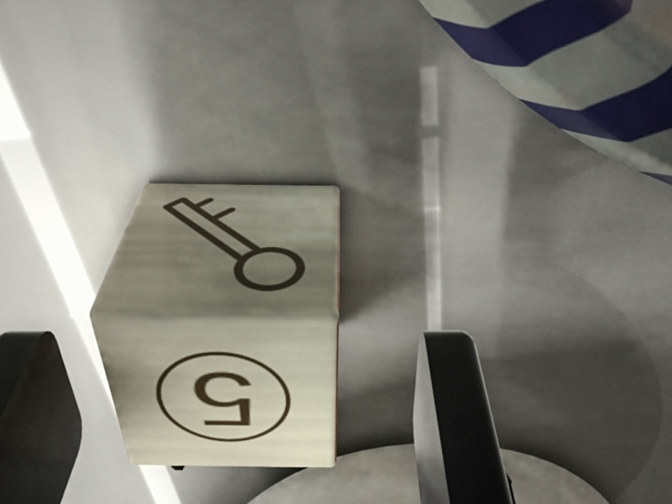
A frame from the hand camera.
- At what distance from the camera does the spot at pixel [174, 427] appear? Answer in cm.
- The depth is 9.6 cm.
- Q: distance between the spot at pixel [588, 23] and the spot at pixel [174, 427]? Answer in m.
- I get 0.072 m.
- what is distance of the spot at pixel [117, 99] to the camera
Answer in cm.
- Around 10.0 cm.
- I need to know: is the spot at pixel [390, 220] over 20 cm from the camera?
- No.
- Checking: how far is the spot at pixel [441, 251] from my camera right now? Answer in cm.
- Close to 11.6 cm.
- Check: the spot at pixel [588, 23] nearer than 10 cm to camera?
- Yes.
